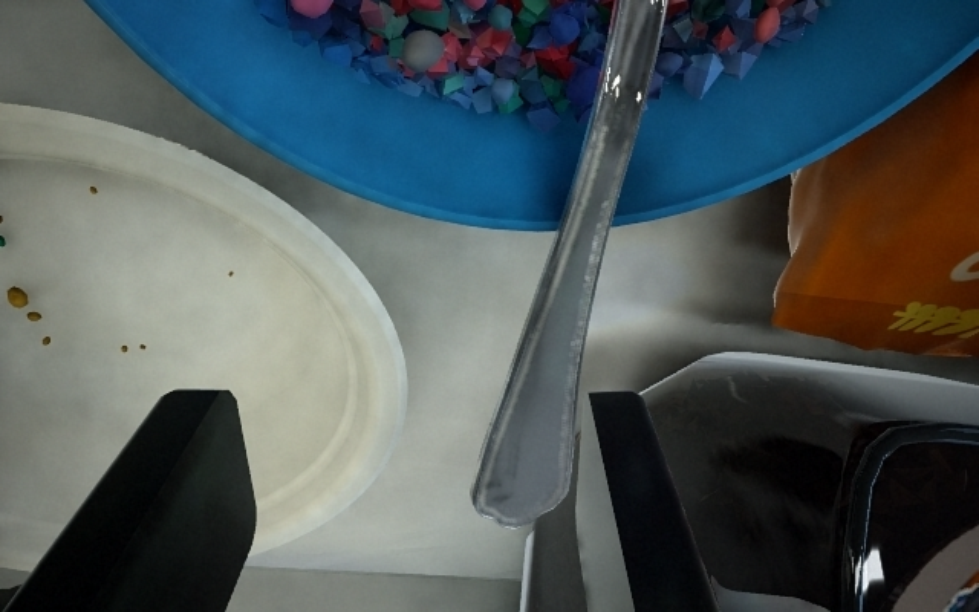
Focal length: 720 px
(1) What's the approach distance from the fingertips to the metal spoon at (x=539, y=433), in centimetres? Return JSON.
Solution: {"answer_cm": 6.3}
(2) which direction should the robot hand go, and how much, to face the red stone at (x=767, y=17) straight on
I need it in centimetres. Return JSON. Use signs: + is right and up.
Solution: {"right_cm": 6.2, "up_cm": 4.3}
(3) In which direction and by how much should the end effector translate sideways to align with the metal spoon, in centimetres? Return JSON. Use signs: + is right.
Solution: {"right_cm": 2.1}
(4) How far forward of the tool tip is the grey stone at (x=424, y=52), along the tool axis, in centimetres? Return JSON.
Solution: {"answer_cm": 6.6}
(5) Which one is closer to the fingertips here, the spot at pixel (x=452, y=393) or the spot at pixel (x=352, y=146)? Return JSON.
Solution: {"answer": "spot at pixel (x=352, y=146)"}
(6) How far away from the fingertips is the spot at pixel (x=650, y=357), in centimetres? Return JSON.
Solution: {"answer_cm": 19.4}
(7) From where this photo was taken, how far away is the red stone at (x=767, y=17), in centimetres? Return JSON.
Solution: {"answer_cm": 13.7}
(8) In the picture from the camera on the wrist, what's the up/down difference between the grey stone at (x=424, y=52) and the gripper's direction line, in centimetres? Return JSON. Use signs: + is up.
Solution: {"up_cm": 3.8}
